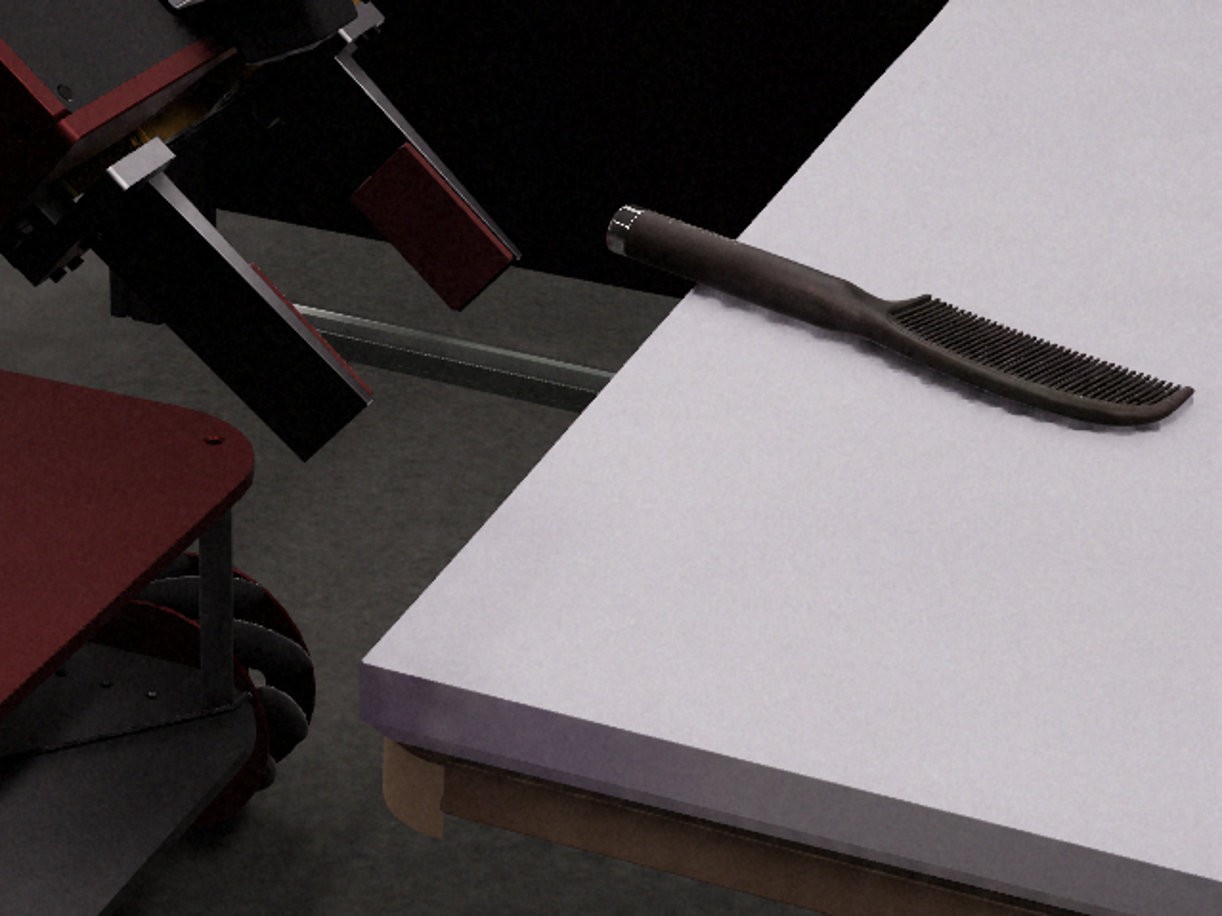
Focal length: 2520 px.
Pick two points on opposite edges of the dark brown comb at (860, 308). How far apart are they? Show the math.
True size: about 21.5 cm
Edge pixels: (610, 220), (1165, 416)
Apparent size = sqrt((1165 - 610)^2 + (416 - 220)^2) = 589 px
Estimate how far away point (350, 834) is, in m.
1.709
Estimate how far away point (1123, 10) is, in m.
1.258
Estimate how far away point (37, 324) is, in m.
2.455
